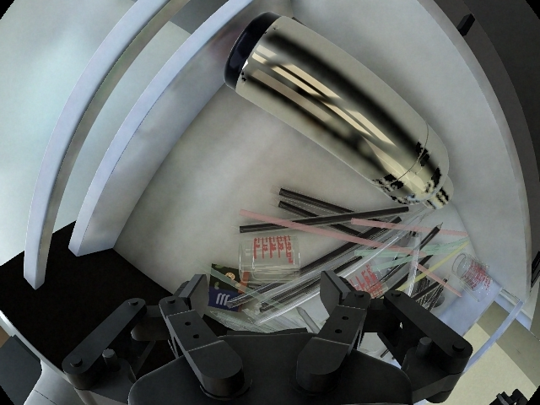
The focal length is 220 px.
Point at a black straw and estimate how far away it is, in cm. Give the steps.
Pixel: (299, 213)
Opposite edges: (270, 199), (312, 216)
Apparent size = sqrt((312 - 270)**2 + (216 - 199)**2) = 45 px
Physical size ~ 4.3 cm
Depth = focal length * physical size / apparent size = 220 * 4.3 / 45 = 21.0 cm
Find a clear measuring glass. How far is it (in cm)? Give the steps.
Pixel: (270, 268)
Opposite edges: (237, 258), (300, 258)
Apparent size = 300 - 237 = 63 px
Physical size ~ 5.2 cm
Depth = focal length * physical size / apparent size = 220 * 5.2 / 63 = 18.2 cm
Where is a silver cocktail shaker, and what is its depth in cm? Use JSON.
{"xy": [266, 56], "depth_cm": 11.2}
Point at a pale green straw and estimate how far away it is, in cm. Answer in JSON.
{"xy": [213, 271], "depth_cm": 19.9}
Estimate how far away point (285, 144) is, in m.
0.196
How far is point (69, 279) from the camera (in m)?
0.137
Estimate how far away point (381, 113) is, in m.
0.122
